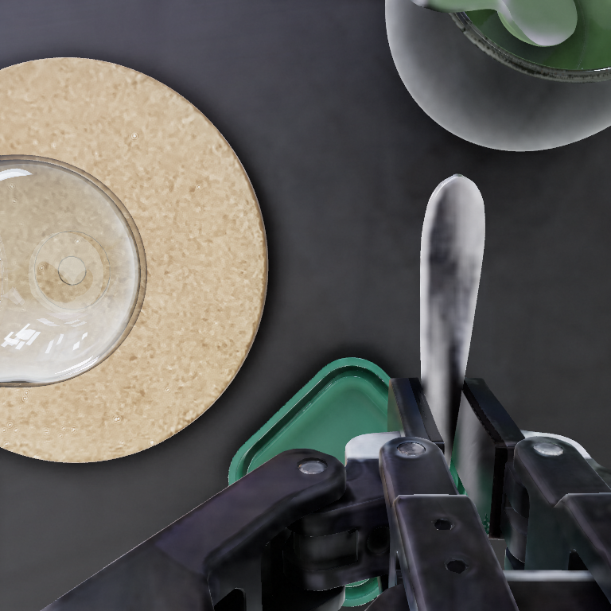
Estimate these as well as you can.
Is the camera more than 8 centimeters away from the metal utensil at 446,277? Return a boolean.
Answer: true
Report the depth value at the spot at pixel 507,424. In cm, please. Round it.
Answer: 14 centimeters
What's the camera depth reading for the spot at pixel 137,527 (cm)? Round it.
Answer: 32 centimeters
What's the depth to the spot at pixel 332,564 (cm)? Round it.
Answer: 12 centimeters
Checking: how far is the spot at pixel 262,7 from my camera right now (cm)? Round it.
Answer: 30 centimeters
